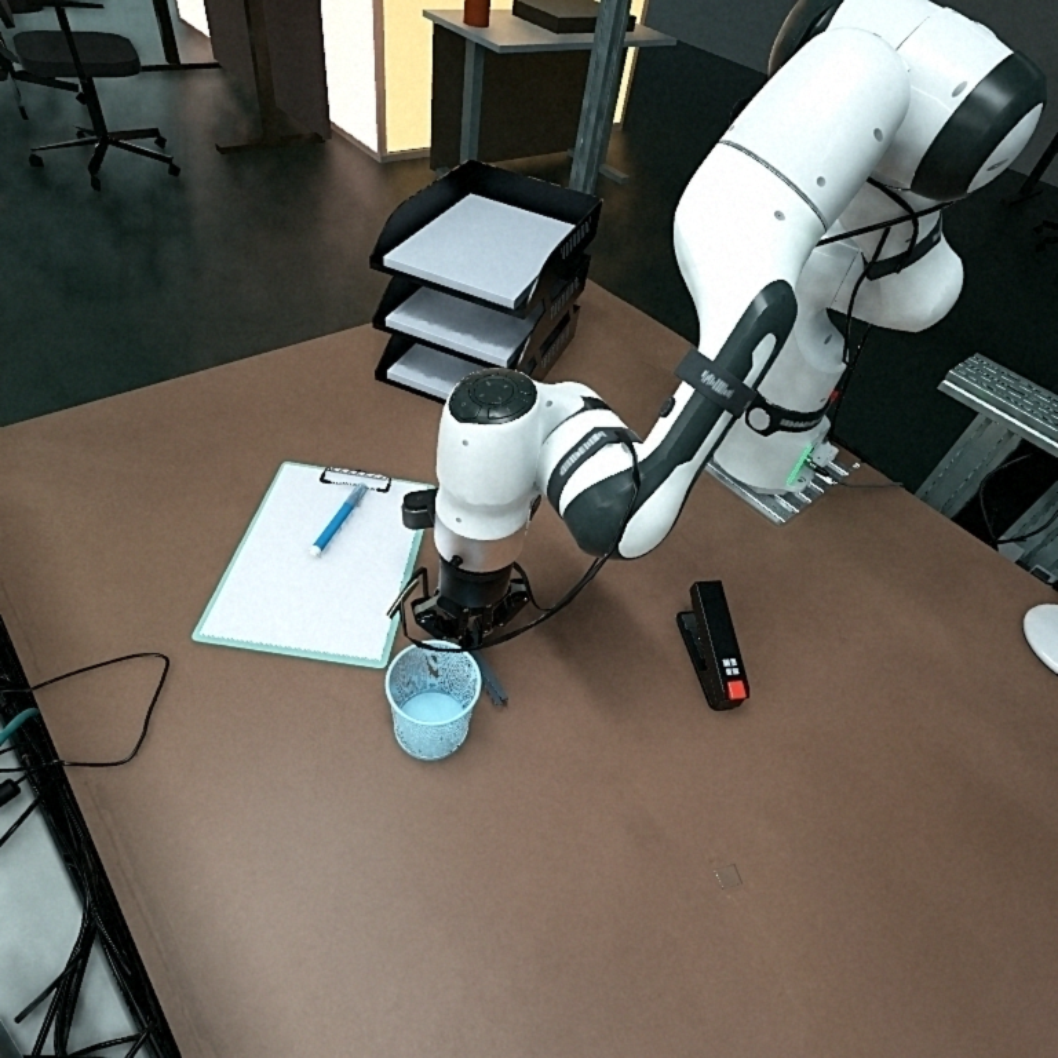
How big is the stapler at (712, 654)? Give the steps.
Physical size ~ 15.4 cm
Opposite edges: (694, 584), (728, 710)
Size in the image = sqrt((728 - 694)**2 + (710 - 584)**2) = 131 px
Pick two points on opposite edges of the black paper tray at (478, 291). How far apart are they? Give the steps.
Physical size ~ 43.5 cm
Opposite edges: (440, 403), (509, 171)
Size in the image = sqrt((509 - 440)**2 + (403 - 171)**2) = 242 px
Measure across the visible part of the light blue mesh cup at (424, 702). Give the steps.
Physical size ~ 8.3 cm
Opposite edges: (387, 698), (472, 709)
Size in the image = sqrt((472 - 387)**2 + (709 - 698)**2) = 86 px
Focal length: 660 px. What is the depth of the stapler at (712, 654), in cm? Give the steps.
Distance from the camera = focal length * physical size / size in the image = 660 * 15.4 / 131 = 77.6 cm
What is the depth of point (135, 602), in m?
0.779
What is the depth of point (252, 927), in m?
0.579
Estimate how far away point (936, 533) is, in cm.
105.7
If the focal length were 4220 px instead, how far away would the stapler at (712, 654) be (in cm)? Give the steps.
Distance from the camera = focal length * physical size / size in the image = 4220 * 15.4 / 131 = 496.1 cm
